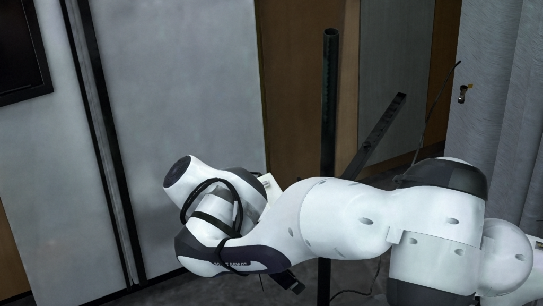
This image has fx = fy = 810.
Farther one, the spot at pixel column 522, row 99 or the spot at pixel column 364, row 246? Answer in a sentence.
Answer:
I'd go with the spot at pixel column 522, row 99.
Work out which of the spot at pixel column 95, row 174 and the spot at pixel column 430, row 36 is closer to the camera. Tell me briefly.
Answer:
The spot at pixel column 95, row 174, it seems.
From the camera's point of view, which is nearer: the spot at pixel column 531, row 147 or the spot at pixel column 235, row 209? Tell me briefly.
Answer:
the spot at pixel column 235, row 209
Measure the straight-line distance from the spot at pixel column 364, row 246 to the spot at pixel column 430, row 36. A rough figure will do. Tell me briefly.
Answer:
Straight line: 2.1 m.
